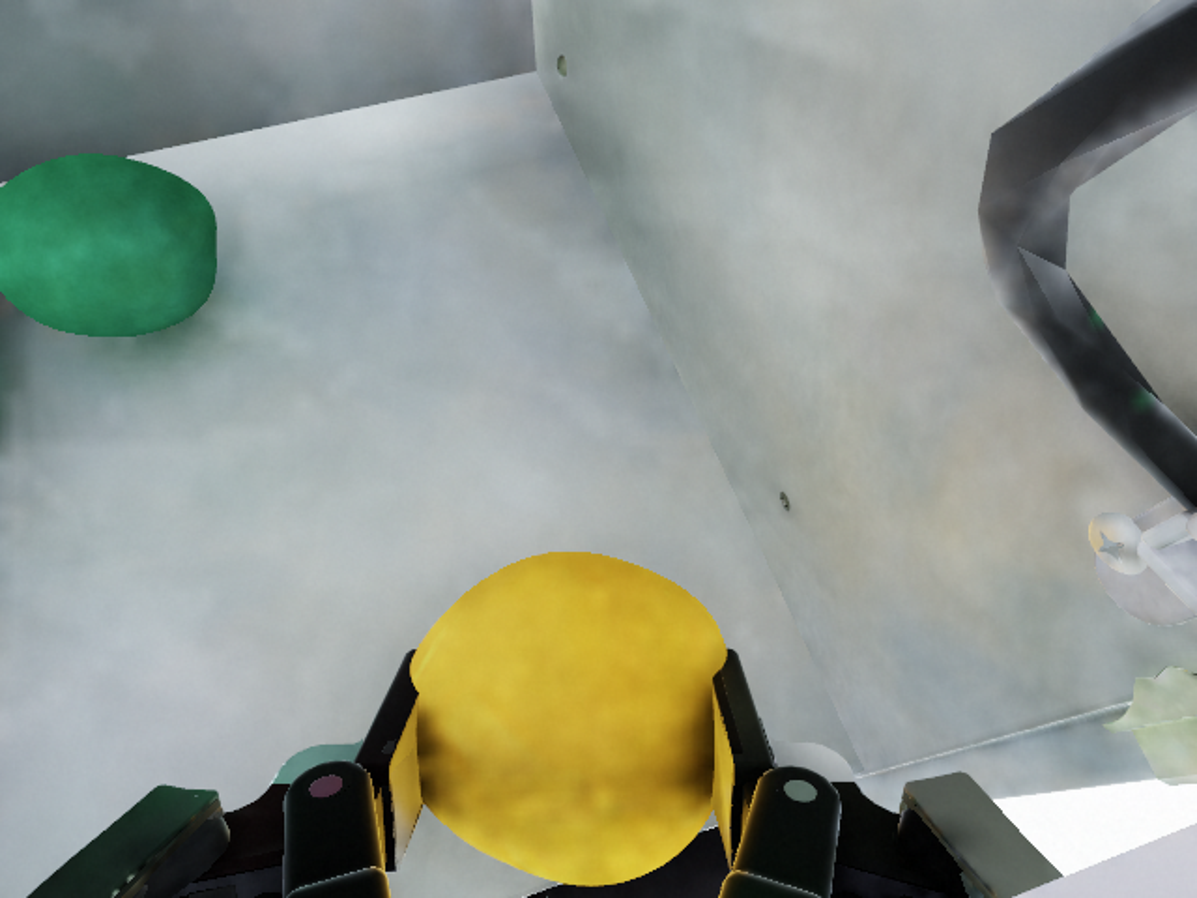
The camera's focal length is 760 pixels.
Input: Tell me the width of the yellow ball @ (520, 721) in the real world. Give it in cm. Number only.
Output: 5.3
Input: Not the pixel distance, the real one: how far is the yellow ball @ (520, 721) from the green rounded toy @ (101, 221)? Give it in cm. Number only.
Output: 17.2
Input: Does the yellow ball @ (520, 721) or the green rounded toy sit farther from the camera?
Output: green rounded toy
